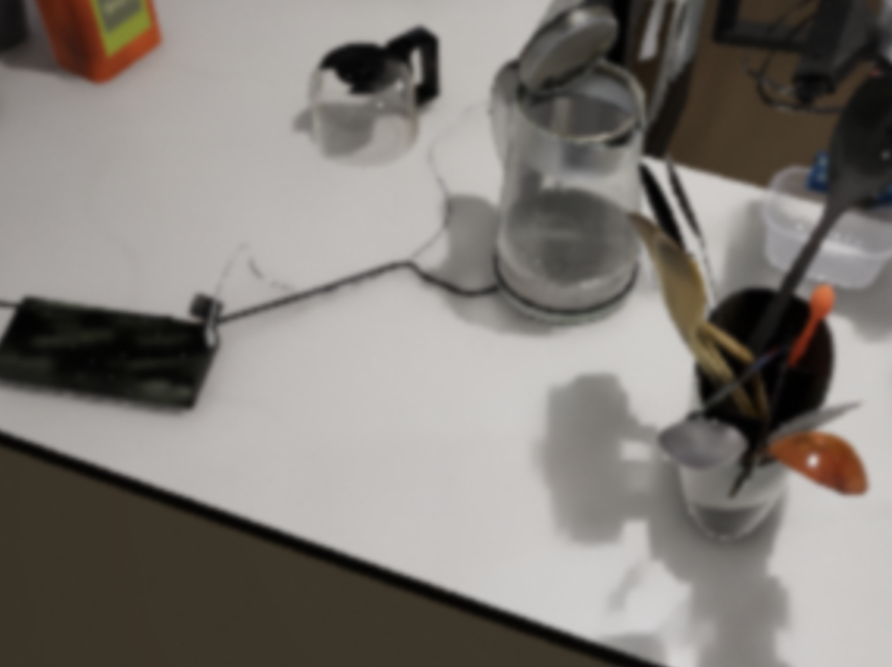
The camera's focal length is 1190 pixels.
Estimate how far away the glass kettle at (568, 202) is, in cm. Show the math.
True span ≈ 29.9 cm
Edges: (568, 9), (568, 309)
Span in the image = 309 - 9 = 300 px
Depth = focal length · true span / span in the image = 1190 · 29.9 / 300 = 118.6 cm
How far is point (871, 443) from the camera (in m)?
1.193
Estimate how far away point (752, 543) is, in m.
1.124
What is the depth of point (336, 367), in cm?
123.3
